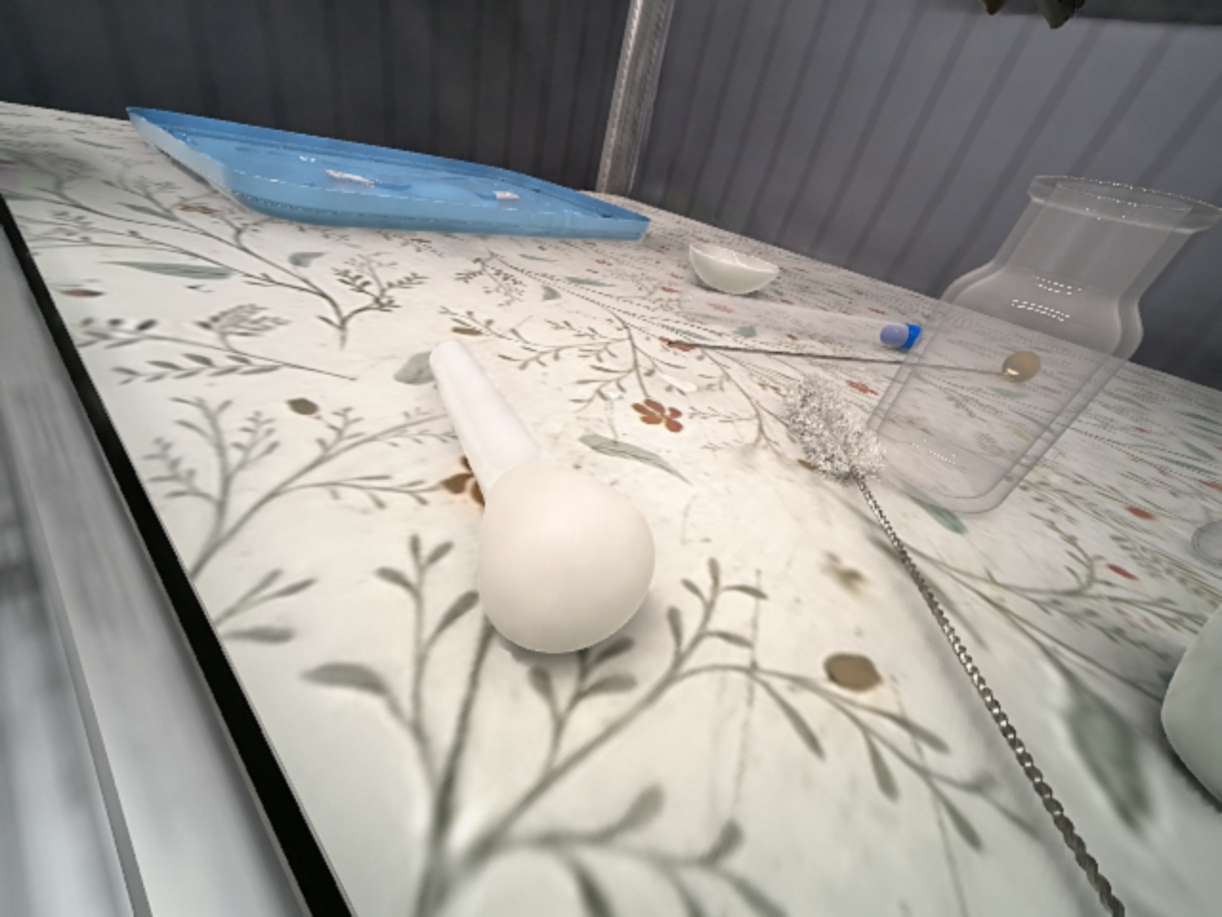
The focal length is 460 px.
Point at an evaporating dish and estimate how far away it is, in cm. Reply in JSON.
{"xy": [713, 270], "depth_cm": 30.5}
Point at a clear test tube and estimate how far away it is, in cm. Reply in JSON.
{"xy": [800, 316], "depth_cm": 26.2}
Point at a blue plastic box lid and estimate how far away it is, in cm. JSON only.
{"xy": [392, 199], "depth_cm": 25.2}
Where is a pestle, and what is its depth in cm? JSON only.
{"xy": [545, 591], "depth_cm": 5.7}
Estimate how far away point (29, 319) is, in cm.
12.0
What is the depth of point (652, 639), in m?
0.078
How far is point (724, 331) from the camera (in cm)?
24.6
